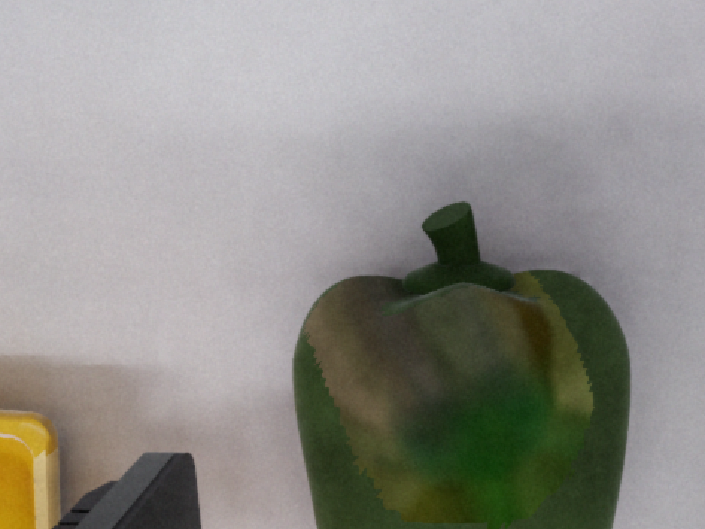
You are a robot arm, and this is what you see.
Quick one: fingertip distance to the surface at <589, 263>? (in millimetres)

Approximately 68mm.

which way to nudge the arm for the surface at <91, 111>, left or right

Confirmed: left.

Which way, up or down in its own camera frame, should the end effector shift to point directly at the surface at <91, 111>?

Needs to go up.

